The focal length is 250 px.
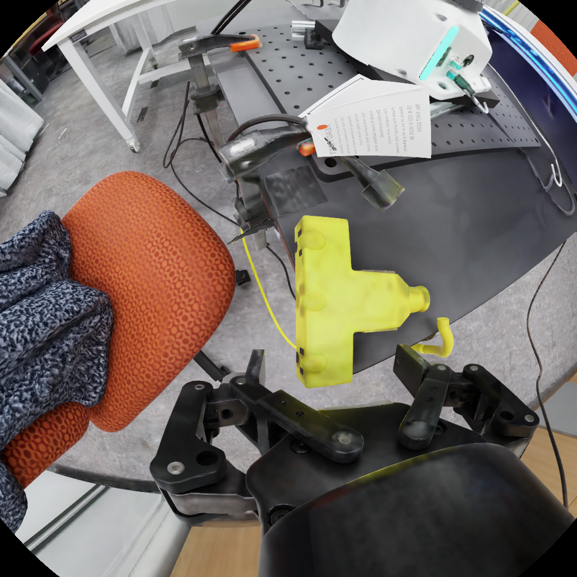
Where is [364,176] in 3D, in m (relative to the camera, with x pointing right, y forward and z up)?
(0.056, 0.168, 0.082)

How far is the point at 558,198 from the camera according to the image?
0.23m

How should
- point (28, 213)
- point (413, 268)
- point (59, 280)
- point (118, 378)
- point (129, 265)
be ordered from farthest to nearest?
point (28, 213)
point (129, 265)
point (118, 378)
point (59, 280)
point (413, 268)

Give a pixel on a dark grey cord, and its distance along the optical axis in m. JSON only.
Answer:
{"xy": [274, 117], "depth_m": 0.170}

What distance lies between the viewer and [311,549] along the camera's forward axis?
25 millimetres

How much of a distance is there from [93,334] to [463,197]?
0.60m

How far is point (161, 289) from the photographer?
451 mm

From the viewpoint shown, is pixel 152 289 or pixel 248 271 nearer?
pixel 152 289

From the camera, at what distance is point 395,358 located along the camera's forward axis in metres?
0.15

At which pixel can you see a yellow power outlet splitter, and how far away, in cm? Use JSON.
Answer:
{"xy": [340, 308], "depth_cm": 15.4}

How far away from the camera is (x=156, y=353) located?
41.5 centimetres

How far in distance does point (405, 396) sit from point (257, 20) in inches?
48.91

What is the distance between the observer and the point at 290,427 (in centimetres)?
7.4

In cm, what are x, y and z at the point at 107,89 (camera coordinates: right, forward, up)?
(-76.5, 64.2, 84.1)

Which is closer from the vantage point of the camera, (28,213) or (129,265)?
(129,265)

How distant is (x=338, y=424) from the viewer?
2.87 inches

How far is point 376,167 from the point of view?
203 millimetres

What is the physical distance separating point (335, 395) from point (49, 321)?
91.6 centimetres

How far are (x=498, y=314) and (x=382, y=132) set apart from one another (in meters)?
1.34
